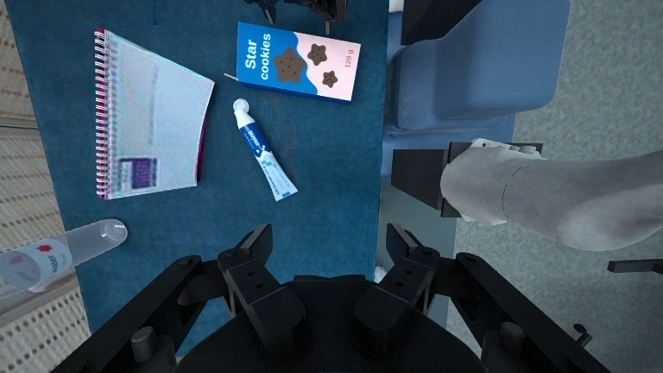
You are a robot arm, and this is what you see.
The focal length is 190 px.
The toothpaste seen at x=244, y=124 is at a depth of 37 centimeters.
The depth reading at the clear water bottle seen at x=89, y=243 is 37 centimeters.
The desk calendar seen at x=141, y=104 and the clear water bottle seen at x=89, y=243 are 30 centimeters apart.
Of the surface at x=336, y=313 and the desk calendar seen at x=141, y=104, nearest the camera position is the surface at x=336, y=313.
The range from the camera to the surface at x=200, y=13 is 37 centimeters.
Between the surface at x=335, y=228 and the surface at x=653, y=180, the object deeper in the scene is the surface at x=335, y=228.
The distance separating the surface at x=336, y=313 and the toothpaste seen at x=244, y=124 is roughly 38 centimeters.
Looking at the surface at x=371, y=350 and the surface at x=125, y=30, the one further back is the surface at x=125, y=30.
